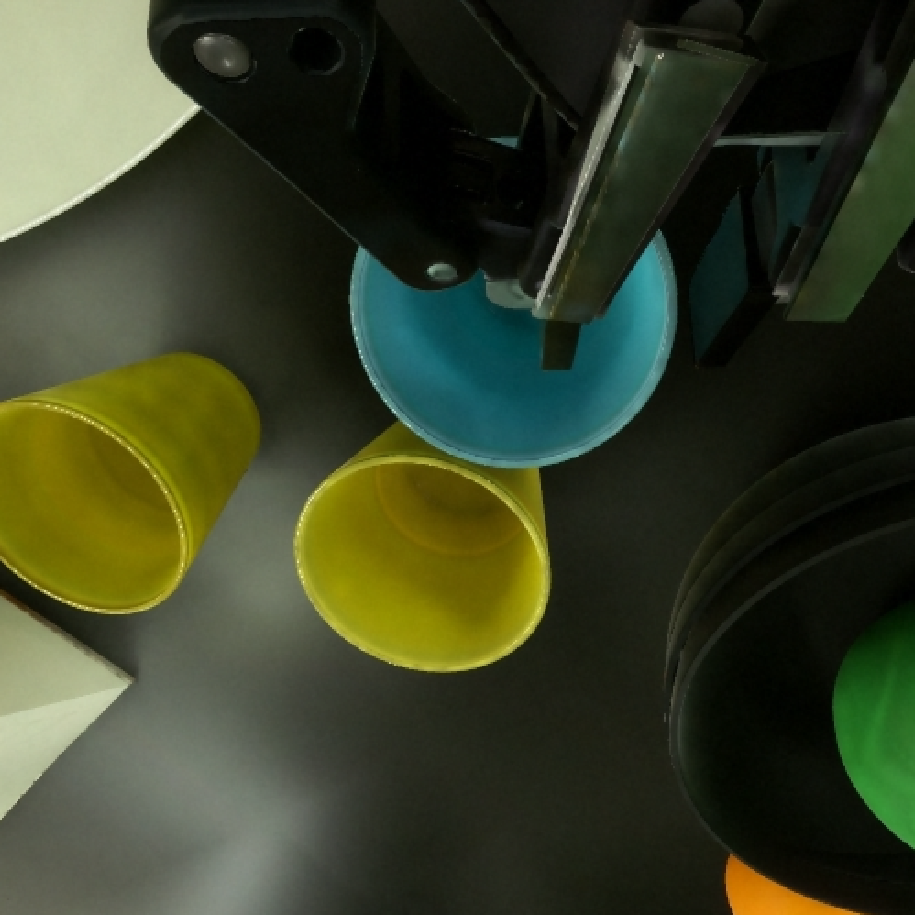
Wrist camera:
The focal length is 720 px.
how much further does the gripper need to advance to be level with the black bowl located at column 758, row 530
Give it in inches.
=> 1.8
Estimate the sideways and vertical offset of the yellow cup located at column 479, row 582 from the gripper's line of sight. Give it in inches.
=> left 1.5; down 1.9
How much should the claw move across and up or down to aim at the black bowl located at column 758, row 530, in inches?
=> right 1.6; down 1.5
Give me the side offset to the spot at column 855, row 615, measured from the fingertips. Give it in inches.
=> right 3.7
Tell the distance of the fingers tips to the spot at column 741, row 448. Give it in inches.
=> 4.6
Estimate how far from the lens the yellow cup located at column 479, row 582 is. Give it in inches.
=> 10.1
Project the fingertip-to-spot at column 855, row 615 vector onto the approach axis: how long is it, in inches?
=> 4.0
